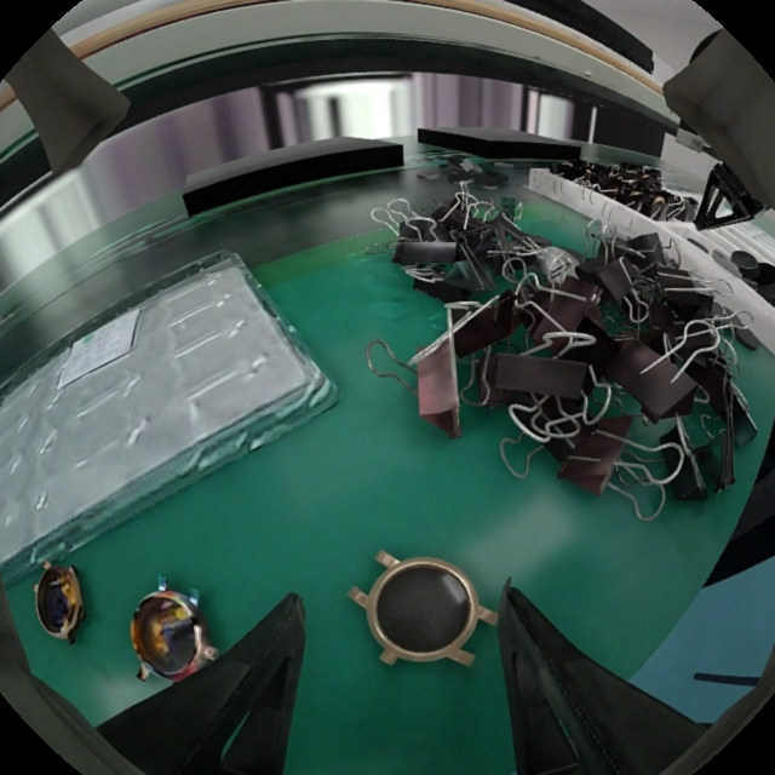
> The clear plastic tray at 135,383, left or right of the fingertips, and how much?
Maybe 178 mm left.
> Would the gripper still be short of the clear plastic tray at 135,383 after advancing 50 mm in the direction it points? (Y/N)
Y.
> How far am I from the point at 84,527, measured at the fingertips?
174 mm, roughly.
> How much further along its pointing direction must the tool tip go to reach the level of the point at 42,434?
66 mm along the approach axis.
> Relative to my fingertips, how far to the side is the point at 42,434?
Best guess: 263 mm left.
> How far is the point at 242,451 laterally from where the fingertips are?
Maybe 81 mm left.
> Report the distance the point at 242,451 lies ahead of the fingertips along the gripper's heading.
Estimated 77 mm.
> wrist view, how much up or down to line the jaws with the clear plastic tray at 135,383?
Looks like 35 mm up.
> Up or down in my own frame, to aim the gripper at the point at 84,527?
You'd move down.
